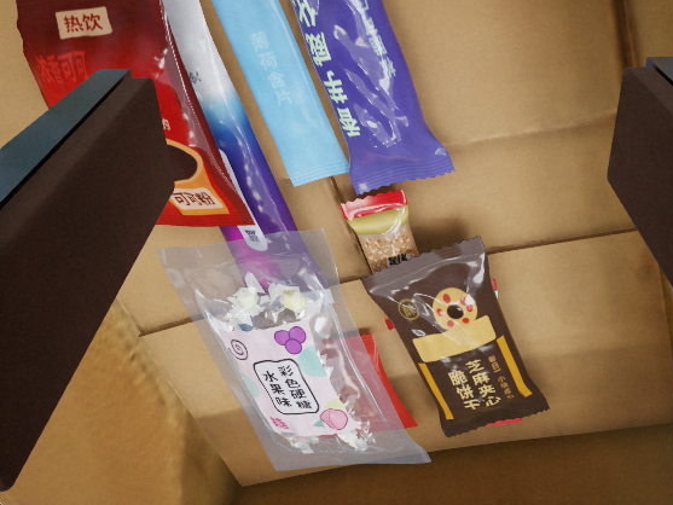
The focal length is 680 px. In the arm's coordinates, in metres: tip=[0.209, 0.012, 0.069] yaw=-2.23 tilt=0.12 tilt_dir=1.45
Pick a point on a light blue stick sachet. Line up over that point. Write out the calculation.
Light blue stick sachet: pixel (261, 15)
Spot straight below the gripper: above the picture
Offset right in the picture ≈ -0.060 m
Offset up in the picture ≈ -0.038 m
Picture right, in the arm's axes = (cos(yaw), sin(yaw)) = (cos(-2.23), sin(-2.23)) = (-0.612, -0.790)
Picture up, in the arm's axes = (-sin(yaw), cos(yaw)) = (0.790, -0.612)
Move = offset right * picture right + offset up * picture up = -0.060 * (-0.612, -0.790) + (-0.038) * (0.790, -0.612) = (0.007, 0.071) m
Goal = tip + move = (0.209, 0.012) + (0.007, 0.071) = (0.216, 0.083) m
Length of the move = sqrt(0.007^2 + 0.071^2) = 0.071 m
Lined up before moving (within 0.02 m)? 0.071 >= 0.02, so no
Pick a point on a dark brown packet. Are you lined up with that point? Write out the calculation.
Dark brown packet: pixel (452, 324)
Spot straight below the gripper: above the picture
Offset right in the picture ≈ 0.012 m
Offset up in the picture ≈ -0.164 m
Picture right, in the arm's axes = (cos(yaw), sin(yaw)) = (cos(-2.23), sin(-2.23)) = (-0.612, -0.790)
Picture up, in the arm's axes = (-sin(yaw), cos(yaw)) = (0.790, -0.612)
Move = offset right * picture right + offset up * picture up = 0.012 * (-0.612, -0.790) + (-0.164) * (0.790, -0.612) = (-0.137, 0.091) m
Goal = tip + move = (0.209, 0.012) + (-0.137, 0.091) = (0.072, 0.103) m
Length of the move = sqrt((-0.137)^2 + 0.091^2) = 0.164 m
Lined up (within 0.02 m)? 0.164 >= 0.02, so no
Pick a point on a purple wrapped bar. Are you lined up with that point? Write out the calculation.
Purple wrapped bar: pixel (370, 122)
Spot straight below the gripper: above the picture
Offset right in the picture ≈ -0.021 m
Offset up in the picture ≈ -0.072 m
Picture right, in the arm's axes = (cos(yaw), sin(yaw)) = (cos(-2.23), sin(-2.23)) = (-0.612, -0.790)
Picture up, in the arm's axes = (-sin(yaw), cos(yaw)) = (0.790, -0.612)
Move = offset right * picture right + offset up * picture up = -0.021 * (-0.612, -0.790) + (-0.072) * (0.790, -0.612) = (-0.044, 0.061) m
Goal = tip + move = (0.209, 0.012) + (-0.044, 0.061) = (0.165, 0.073) m
Length of the move = sqrt((-0.044)^2 + 0.061^2) = 0.075 m
Lined up (within 0.02 m)? 0.075 >= 0.02, so no
